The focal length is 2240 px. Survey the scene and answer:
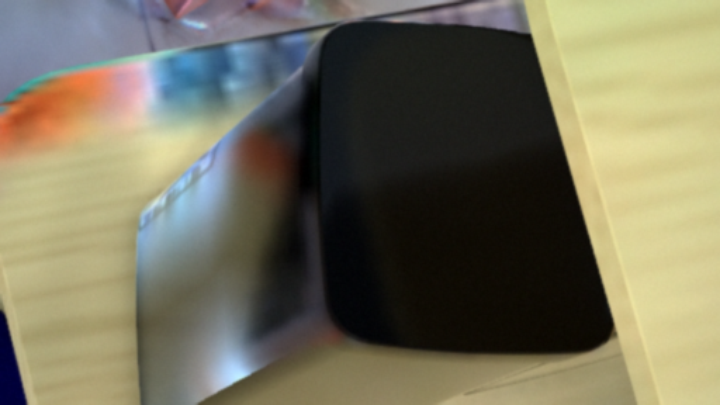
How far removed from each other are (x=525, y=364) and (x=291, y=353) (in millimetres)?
88

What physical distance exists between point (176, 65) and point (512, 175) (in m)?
0.295

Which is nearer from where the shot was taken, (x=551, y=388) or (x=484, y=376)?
(x=484, y=376)

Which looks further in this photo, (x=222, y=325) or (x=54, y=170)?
(x=54, y=170)

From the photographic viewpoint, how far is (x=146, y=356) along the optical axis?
1.012 m

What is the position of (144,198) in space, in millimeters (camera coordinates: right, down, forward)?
(-101, -2, 1047)

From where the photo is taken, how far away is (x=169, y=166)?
3.460 ft

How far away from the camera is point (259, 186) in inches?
33.95

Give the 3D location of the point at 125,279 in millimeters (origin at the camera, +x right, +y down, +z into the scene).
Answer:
(-108, 35, 1035)

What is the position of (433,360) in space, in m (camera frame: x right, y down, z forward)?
(0.027, 0.057, 0.808)

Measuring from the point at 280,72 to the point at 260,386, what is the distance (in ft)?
0.788

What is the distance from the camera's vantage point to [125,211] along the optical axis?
3.419 ft

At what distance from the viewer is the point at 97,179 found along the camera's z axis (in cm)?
104.1

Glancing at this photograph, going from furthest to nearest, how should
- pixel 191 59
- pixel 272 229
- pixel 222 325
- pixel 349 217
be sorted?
pixel 191 59 > pixel 222 325 > pixel 272 229 > pixel 349 217

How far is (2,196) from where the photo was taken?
1024 millimetres

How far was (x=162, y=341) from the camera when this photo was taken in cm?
98.7

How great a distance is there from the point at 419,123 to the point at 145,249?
25.2 centimetres

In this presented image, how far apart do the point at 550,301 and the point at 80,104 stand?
321mm

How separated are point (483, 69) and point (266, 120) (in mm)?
93

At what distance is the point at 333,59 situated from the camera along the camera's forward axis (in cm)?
80.2

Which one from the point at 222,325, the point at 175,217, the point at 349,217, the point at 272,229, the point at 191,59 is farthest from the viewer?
the point at 191,59

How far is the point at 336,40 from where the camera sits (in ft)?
2.638

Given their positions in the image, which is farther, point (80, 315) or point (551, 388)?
point (551, 388)
